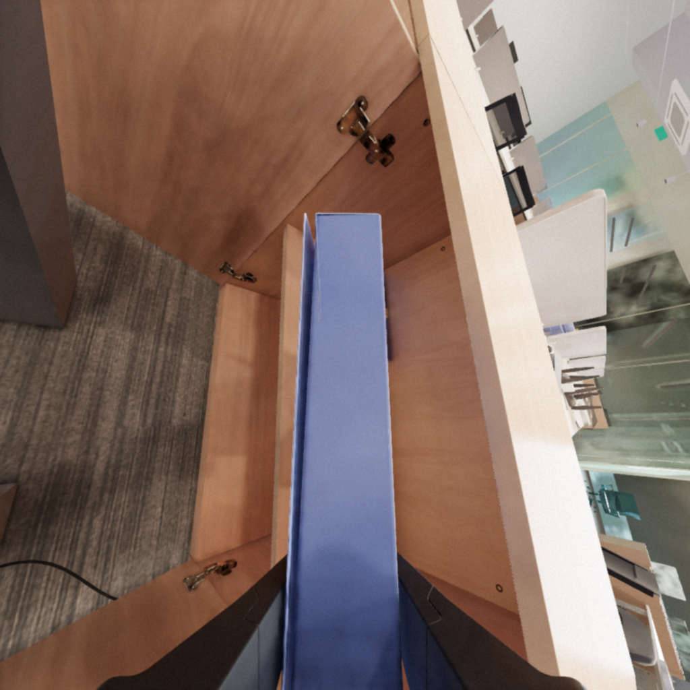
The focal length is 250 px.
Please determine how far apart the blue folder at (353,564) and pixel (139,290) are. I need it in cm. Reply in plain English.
Pixel (139,290) lies at a distance from the blue folder at (353,564) of about 97.8 centimetres.
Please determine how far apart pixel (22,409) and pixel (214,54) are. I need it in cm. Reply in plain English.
Pixel (214,54) lies at a distance from pixel (22,409) of about 83.2 centimetres.
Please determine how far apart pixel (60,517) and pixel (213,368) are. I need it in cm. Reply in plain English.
Pixel (213,368) lies at a distance from pixel (60,517) of about 47.2 centimetres.
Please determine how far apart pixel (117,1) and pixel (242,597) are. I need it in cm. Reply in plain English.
Pixel (242,597) lies at a distance from pixel (117,1) of about 70.3 centimetres.
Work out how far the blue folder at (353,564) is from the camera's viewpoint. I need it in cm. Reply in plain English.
The image puts the blue folder at (353,564) at a depth of 8.7 centimetres.
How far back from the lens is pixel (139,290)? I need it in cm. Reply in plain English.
Pixel (139,290) is at a depth of 77.4 centimetres.
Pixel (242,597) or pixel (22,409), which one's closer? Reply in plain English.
In the depth comparison of pixel (22,409) and pixel (242,597), the closer one is pixel (242,597).
